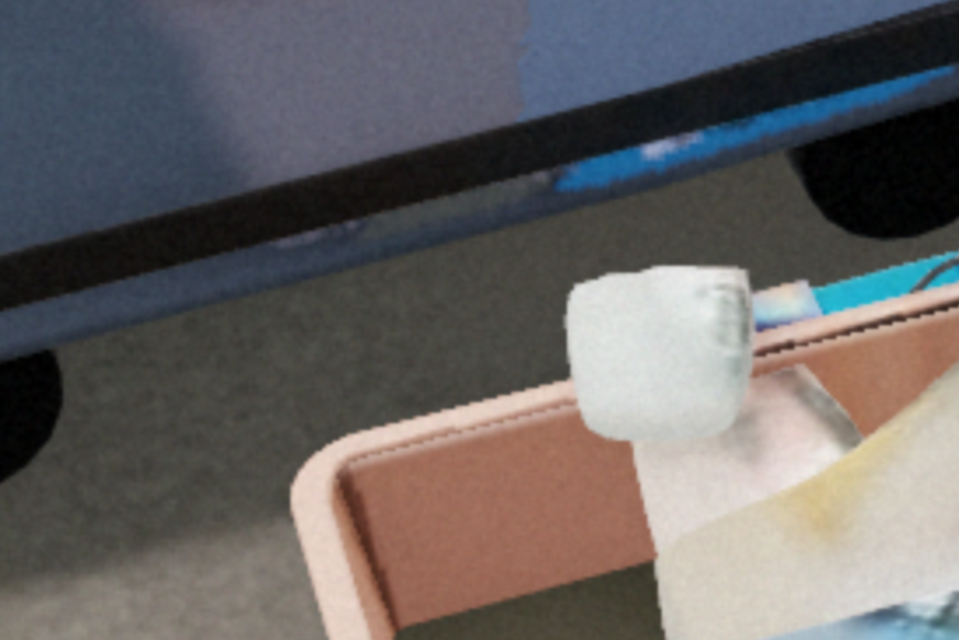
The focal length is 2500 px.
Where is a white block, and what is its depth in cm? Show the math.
Position in the image: (642, 333)
Edges: (570, 353), (751, 353)
Apparent span = 751 − 570 = 181 px
Real span ≈ 6.7 cm
Depth = focal length × real span / apparent span = 2500 × 6.7 / 181 = 92.5 cm
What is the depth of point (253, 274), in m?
1.058
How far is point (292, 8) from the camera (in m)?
0.982
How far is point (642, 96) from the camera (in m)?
1.069
